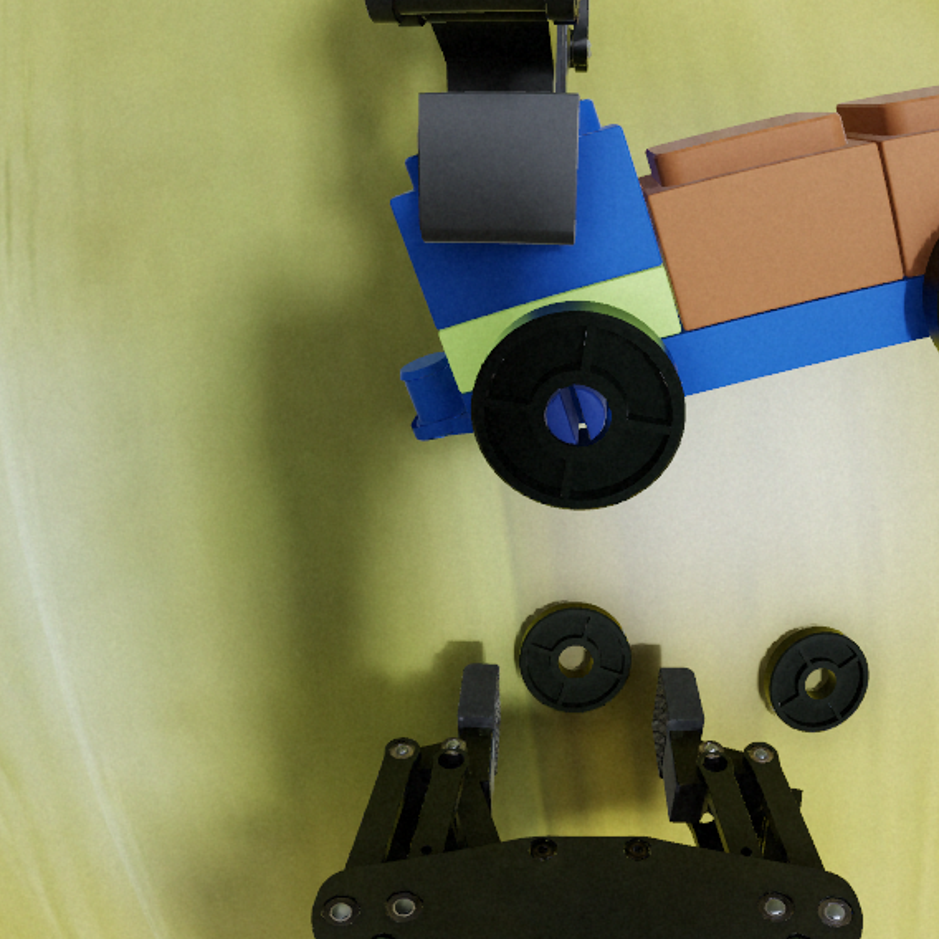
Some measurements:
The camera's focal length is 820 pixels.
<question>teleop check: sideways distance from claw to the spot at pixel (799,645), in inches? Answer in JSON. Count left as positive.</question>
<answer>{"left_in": -2.1}</answer>
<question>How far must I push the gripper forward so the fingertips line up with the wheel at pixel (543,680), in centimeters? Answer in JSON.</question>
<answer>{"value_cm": 1.4}</answer>
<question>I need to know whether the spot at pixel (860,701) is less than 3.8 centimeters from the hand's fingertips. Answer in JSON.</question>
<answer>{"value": false}</answer>
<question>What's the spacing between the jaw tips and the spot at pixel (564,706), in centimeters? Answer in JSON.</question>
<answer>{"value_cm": 1.3}</answer>
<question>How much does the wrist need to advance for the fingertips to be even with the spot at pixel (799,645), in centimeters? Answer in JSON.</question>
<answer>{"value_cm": 1.5}</answer>
